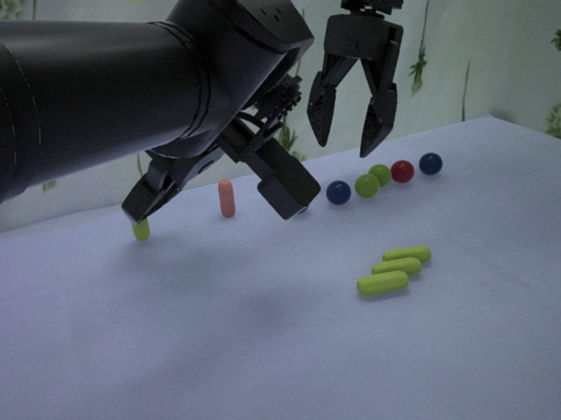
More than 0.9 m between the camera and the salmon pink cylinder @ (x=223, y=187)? nope
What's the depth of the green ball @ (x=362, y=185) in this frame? 0.66 m
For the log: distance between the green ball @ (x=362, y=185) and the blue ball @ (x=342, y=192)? 0.03 m
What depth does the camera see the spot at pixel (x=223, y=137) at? 0.45 m
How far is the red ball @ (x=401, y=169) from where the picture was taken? 0.70 m
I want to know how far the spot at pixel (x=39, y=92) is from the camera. 0.19 m
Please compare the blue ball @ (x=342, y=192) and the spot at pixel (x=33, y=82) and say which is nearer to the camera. the spot at pixel (x=33, y=82)
